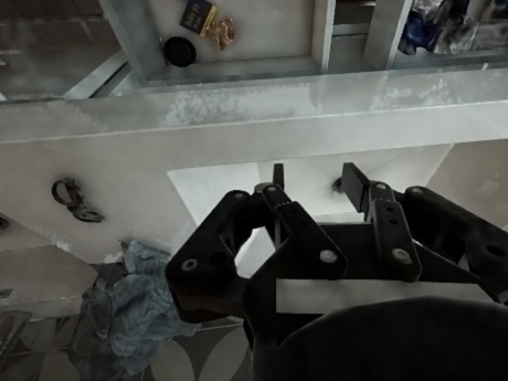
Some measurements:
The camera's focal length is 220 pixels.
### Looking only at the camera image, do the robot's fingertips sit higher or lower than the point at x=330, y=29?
In the camera image, the robot's fingertips appear lower than the point at x=330, y=29.

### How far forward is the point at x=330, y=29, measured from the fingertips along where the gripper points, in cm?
Around 21.2 cm forward.

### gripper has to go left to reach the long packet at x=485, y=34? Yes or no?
No

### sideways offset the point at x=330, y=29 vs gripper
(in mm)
That's 56 mm right.

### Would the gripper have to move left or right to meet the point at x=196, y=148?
Left, I think.

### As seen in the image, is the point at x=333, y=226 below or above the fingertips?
In the image, the point at x=333, y=226 is below the fingertips.

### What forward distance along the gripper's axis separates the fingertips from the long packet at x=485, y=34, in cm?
The long packet at x=485, y=34: 26.7 cm.

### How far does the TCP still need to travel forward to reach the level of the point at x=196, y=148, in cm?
It's 4.4 cm.

